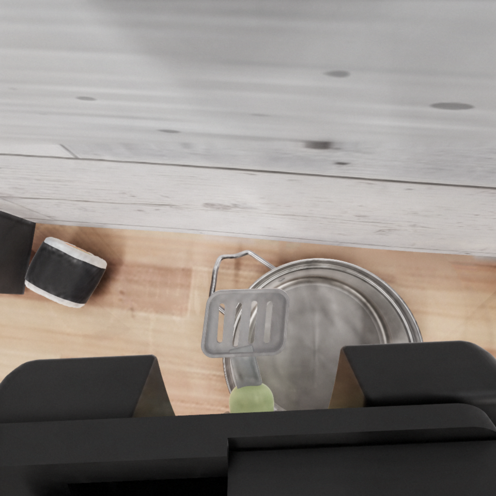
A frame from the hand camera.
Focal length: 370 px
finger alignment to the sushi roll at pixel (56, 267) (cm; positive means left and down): (10.0, -3.6)
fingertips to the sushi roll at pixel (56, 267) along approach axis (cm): 6.7
